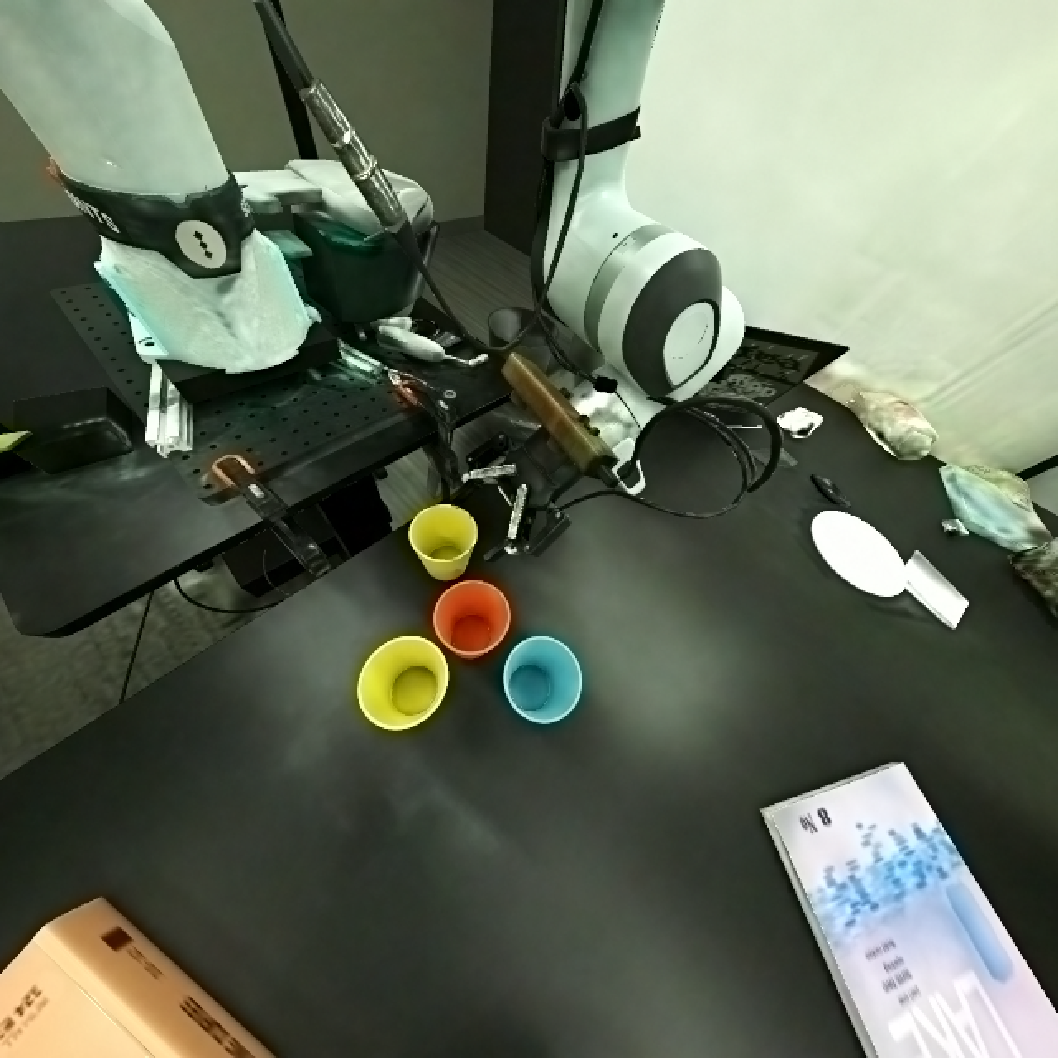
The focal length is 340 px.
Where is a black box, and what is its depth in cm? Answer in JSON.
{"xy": [68, 419], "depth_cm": 33.3}
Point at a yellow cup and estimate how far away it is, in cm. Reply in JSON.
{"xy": [433, 536], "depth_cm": 44.4}
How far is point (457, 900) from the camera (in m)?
0.30
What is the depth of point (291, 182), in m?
0.39
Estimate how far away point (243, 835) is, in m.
0.29
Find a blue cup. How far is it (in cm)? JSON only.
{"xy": [554, 673], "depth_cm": 38.4}
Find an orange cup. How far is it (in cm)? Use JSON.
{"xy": [471, 629], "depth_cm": 41.6}
